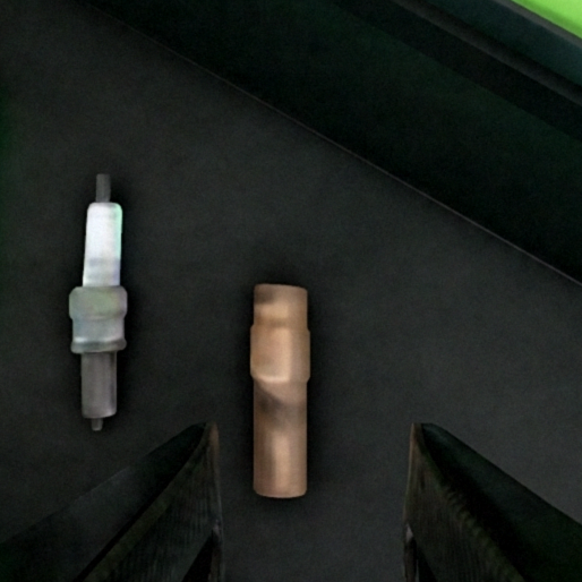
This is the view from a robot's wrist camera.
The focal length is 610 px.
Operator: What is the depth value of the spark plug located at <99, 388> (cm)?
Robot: 17.3
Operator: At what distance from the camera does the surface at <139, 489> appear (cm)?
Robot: 5.7
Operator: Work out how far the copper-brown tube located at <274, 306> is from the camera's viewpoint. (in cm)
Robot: 16.7
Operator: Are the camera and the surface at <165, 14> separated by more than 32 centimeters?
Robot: No
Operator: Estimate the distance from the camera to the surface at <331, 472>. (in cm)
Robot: 18.0
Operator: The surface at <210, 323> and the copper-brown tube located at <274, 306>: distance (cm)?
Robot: 2.6
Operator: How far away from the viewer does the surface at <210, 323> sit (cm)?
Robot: 18.3
